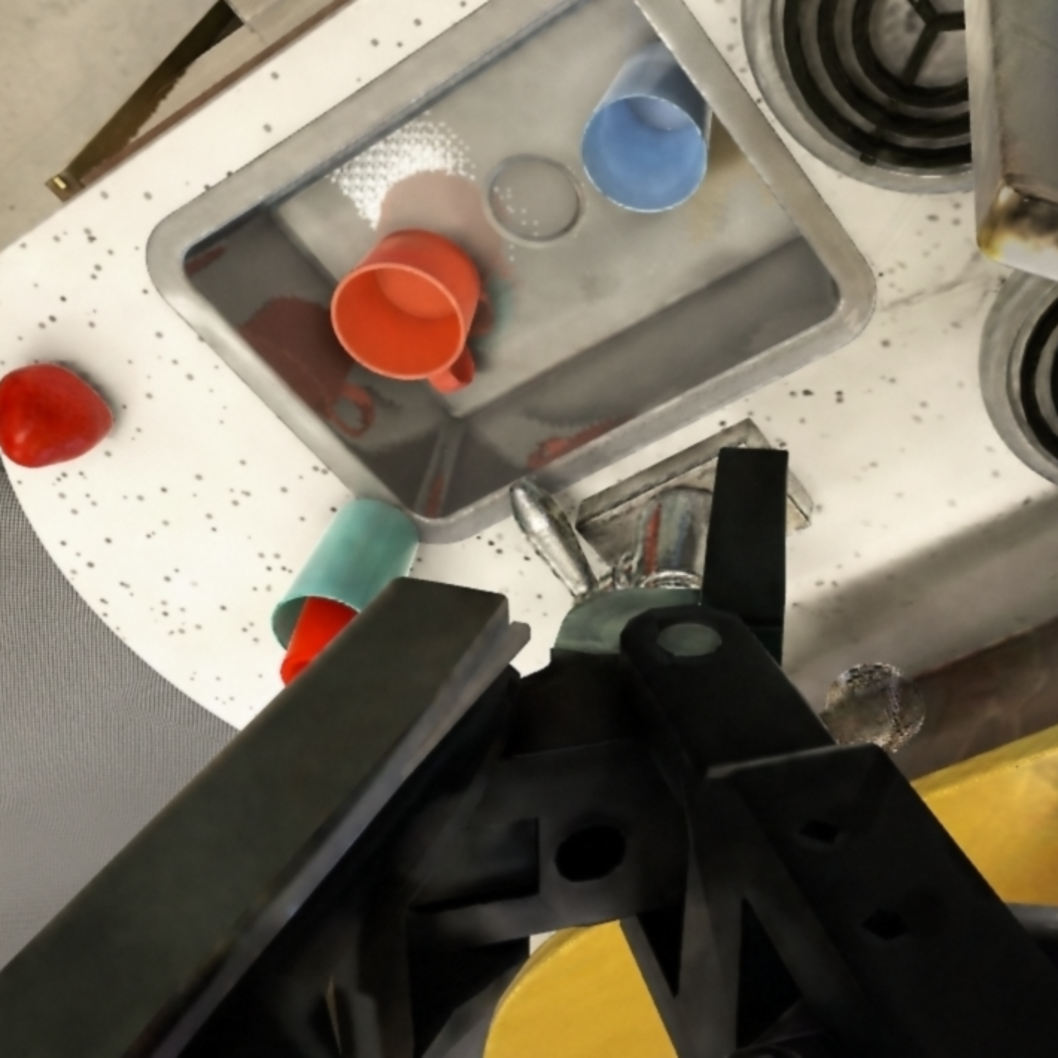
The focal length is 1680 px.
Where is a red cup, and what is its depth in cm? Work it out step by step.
Position in the image: (403, 327)
Edges: (399, 378), (410, 229)
Size in the image = sqrt((410 - 399)**2 + (378 - 229)**2) = 149 px
Actual size ~ 6.4 cm
Depth = focal length * actual size / size in the image = 1680 * 6.4 / 149 = 72.2 cm
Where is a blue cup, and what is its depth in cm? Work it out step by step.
Position in the image: (629, 128)
Edges: (602, 99), (707, 166)
Size in the image = sqrt((707 - 602)**2 + (166 - 99)**2) = 125 px
Actual size ~ 4.6 cm
Depth = focal length * actual size / size in the image = 1680 * 4.6 / 125 = 61.8 cm
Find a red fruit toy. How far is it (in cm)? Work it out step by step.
Position in the image: (32, 395)
Edges: (4, 377), (83, 455)
Size in the image = sqrt((83 - 4)**2 + (455 - 377)**2) = 111 px
Actual size ~ 4.4 cm
Depth = focal length * actual size / size in the image = 1680 * 4.4 / 111 = 66.6 cm
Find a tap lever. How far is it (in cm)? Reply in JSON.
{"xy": [544, 513], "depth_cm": 69.7}
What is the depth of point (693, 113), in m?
0.621
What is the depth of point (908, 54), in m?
0.587
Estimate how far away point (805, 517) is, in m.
0.704
